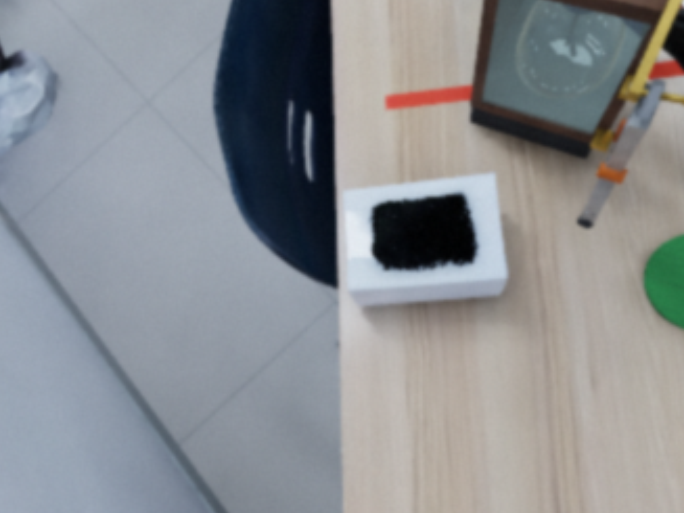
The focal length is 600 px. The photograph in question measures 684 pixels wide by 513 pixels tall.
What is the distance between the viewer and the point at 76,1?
1821 millimetres

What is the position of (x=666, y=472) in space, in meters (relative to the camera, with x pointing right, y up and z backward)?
(0.306, -0.210, -0.616)

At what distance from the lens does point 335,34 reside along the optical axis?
0.808m

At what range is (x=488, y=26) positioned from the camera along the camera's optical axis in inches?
22.42

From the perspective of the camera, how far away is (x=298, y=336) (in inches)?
56.36

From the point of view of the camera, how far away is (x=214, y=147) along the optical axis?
1.608 metres

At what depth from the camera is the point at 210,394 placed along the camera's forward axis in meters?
1.415

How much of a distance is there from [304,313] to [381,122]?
0.761m

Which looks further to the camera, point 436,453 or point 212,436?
point 212,436

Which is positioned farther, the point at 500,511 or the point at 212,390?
the point at 212,390

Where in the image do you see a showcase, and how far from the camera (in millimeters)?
(536, 47), 573 millimeters

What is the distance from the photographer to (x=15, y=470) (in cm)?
78.6

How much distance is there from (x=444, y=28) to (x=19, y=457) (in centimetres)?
82.8

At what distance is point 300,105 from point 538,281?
409 mm

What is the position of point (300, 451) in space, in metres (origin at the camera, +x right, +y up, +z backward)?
(-0.105, -0.446, -1.354)

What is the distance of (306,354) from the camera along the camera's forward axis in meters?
1.416

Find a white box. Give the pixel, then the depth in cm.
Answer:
[488, 262], 61.6 cm

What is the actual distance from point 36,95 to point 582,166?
152.6 cm
